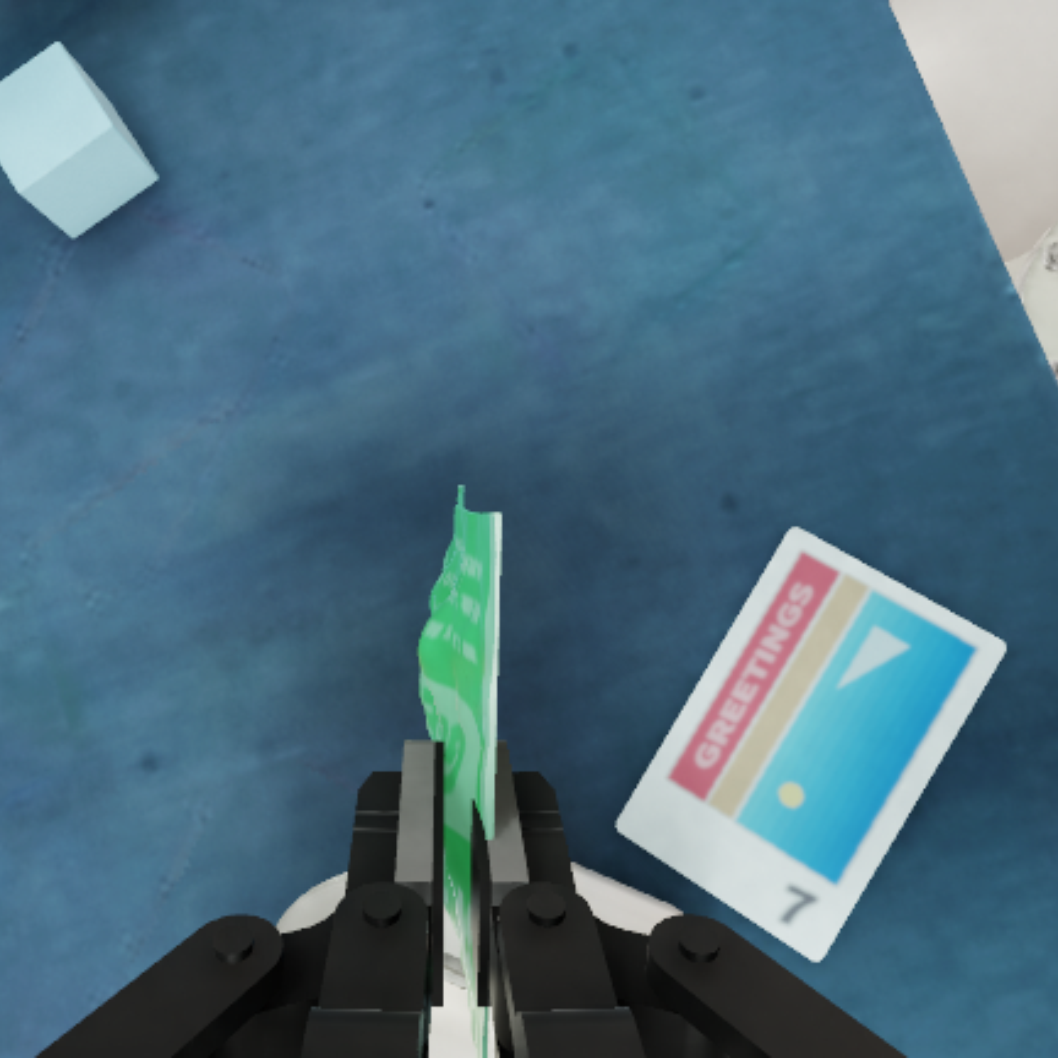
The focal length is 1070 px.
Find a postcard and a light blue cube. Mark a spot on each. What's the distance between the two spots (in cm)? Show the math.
Postcard: pixel (836, 711), depth ≈ 41.8 cm
Light blue cube: pixel (52, 123), depth ≈ 45.5 cm
Difference in the image plane ≈ 40.2 cm
Depth difference = 45.5 - 41.8 = 3.7 cm
Total distance = √(difference in the image plane² + depth difference²) = √(40.2² + 3.7²) = 40.4 cm
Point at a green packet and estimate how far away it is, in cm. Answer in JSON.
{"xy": [468, 564], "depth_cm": 17.1}
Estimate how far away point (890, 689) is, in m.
0.42
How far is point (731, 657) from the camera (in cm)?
42.7
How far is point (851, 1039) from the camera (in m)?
0.12
